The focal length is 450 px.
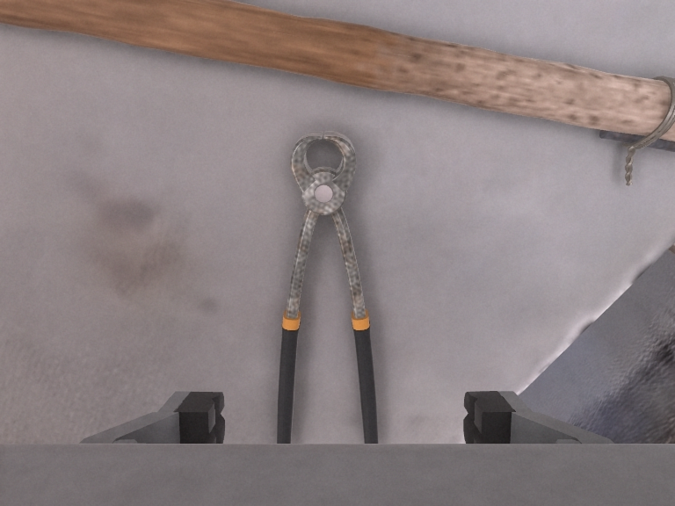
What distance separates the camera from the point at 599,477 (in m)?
0.080

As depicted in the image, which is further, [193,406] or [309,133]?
[309,133]

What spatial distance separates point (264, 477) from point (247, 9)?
0.598ft

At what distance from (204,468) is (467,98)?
181 mm

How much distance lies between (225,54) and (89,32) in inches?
2.33

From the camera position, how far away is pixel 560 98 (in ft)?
0.644

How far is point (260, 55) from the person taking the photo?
0.635 feet

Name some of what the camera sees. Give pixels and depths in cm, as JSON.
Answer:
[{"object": "brown wooden pole", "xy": [139, 25], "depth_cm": 18.7}]

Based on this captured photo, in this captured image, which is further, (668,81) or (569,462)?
(668,81)

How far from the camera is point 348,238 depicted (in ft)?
0.746

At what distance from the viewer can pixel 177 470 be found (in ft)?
0.271

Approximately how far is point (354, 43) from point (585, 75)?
0.102 meters

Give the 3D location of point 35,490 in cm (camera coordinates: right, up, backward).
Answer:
(-5.2, -4.1, -7.7)

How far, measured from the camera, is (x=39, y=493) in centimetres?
7.6

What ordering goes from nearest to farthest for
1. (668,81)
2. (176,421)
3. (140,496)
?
1. (140,496)
2. (176,421)
3. (668,81)

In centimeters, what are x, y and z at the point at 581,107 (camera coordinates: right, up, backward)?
(10.9, 6.5, -19.9)

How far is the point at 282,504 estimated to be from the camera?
0.241 feet

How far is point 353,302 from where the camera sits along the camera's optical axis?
0.241 m
